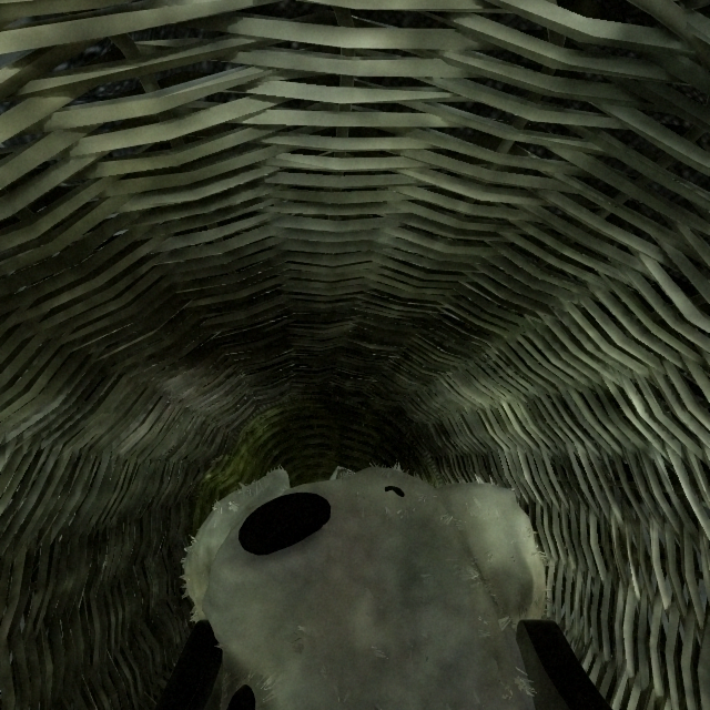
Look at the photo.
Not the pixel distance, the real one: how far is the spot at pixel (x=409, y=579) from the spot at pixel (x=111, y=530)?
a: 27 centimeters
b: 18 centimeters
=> b: 18 centimeters
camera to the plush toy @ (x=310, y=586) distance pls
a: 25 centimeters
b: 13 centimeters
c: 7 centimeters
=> c: 7 centimeters
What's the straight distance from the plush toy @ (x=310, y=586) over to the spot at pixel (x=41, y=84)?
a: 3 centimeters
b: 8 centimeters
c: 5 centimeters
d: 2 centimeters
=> b: 8 centimeters
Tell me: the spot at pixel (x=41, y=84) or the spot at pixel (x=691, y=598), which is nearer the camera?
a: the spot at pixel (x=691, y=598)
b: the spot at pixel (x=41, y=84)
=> b: the spot at pixel (x=41, y=84)
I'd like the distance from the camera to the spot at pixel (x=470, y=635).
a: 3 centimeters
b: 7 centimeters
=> b: 7 centimeters
